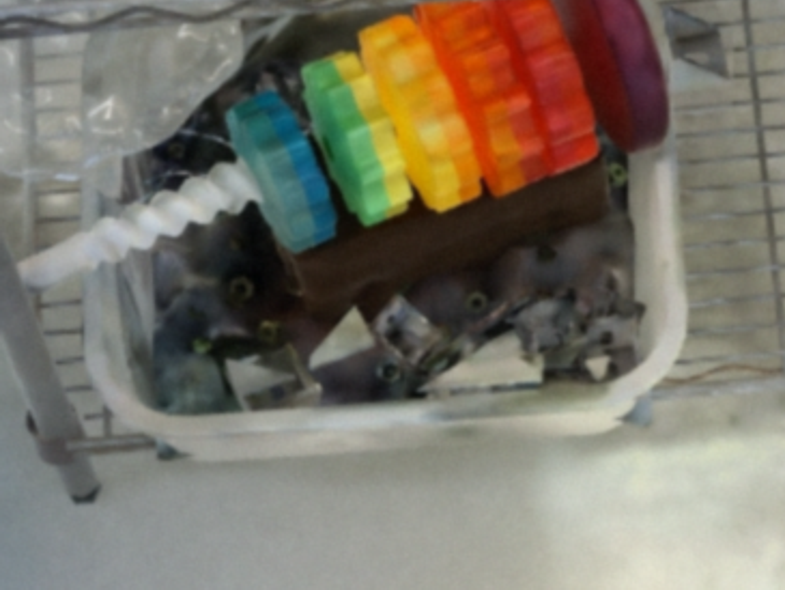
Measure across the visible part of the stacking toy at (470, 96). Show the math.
Real size ~ 21.4 cm
Edge pixels: (316, 139), (656, 45)
Apparent size = sqrt((656 - 316)**2 + (139 - 45)**2) = 353 px
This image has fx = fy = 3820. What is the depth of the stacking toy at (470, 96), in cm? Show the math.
Distance = focal length * real size / apparent size = 3820 * 21.4 / 353 = 231.6 cm
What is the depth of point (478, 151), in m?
2.338
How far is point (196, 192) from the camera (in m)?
2.300
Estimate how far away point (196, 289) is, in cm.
242.7
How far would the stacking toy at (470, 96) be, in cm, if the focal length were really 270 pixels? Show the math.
Distance = focal length * real size / apparent size = 270 * 21.4 / 353 = 16.4 cm
